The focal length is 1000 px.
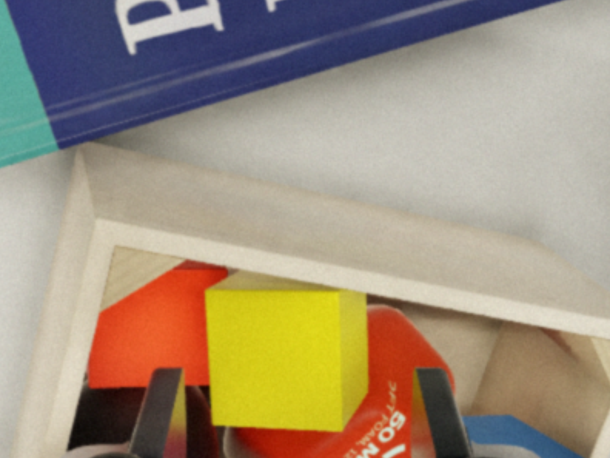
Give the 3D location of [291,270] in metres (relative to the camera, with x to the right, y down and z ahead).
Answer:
(-0.003, 0.008, 0.201)

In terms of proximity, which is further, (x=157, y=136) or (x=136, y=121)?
(x=157, y=136)

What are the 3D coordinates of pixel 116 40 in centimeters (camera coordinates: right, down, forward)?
(-3.6, -3.6, 19.2)

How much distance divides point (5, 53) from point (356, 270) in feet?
0.262

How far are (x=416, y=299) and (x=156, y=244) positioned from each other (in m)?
0.056

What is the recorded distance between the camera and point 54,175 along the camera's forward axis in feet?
0.800

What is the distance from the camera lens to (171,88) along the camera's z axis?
0.651 feet

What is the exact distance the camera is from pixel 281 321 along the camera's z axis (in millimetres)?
209

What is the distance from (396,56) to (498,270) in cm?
6.1

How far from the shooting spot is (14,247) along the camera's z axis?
0.247 m

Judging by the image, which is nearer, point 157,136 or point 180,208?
point 180,208

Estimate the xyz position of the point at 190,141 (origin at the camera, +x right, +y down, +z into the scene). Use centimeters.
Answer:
(-2.9, -2.2, 25.0)

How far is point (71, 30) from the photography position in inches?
7.46

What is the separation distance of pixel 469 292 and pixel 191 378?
0.223 ft

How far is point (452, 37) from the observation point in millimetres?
259

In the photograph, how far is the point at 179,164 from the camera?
9.72 inches

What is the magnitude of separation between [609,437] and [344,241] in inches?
3.15

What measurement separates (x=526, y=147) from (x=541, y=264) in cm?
3.6

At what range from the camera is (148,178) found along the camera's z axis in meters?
0.226

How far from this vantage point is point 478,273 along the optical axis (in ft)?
0.753
